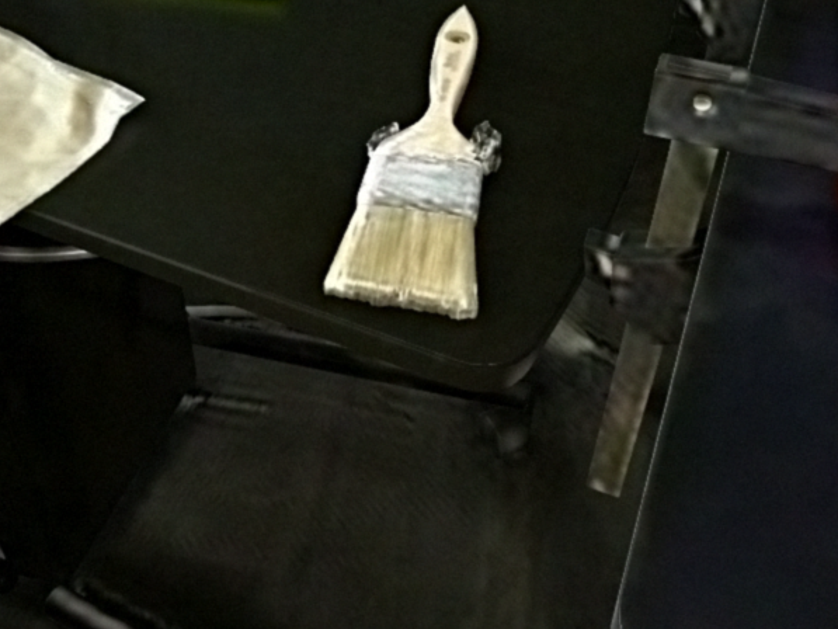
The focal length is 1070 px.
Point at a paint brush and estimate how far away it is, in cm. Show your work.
Location: (409, 215)
Opposite edges: (369, 148), (497, 168)
Size in pixels = √((497 - 369)² + (168 - 148)²) = 130 px
Actual size ≈ 6.0 cm
Distance = focal length · actual size / size in pixels = 1070 · 6.0 / 130 = 49.4 cm
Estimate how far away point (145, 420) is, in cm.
108.0
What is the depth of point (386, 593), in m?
1.064
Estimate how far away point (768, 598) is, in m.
0.272
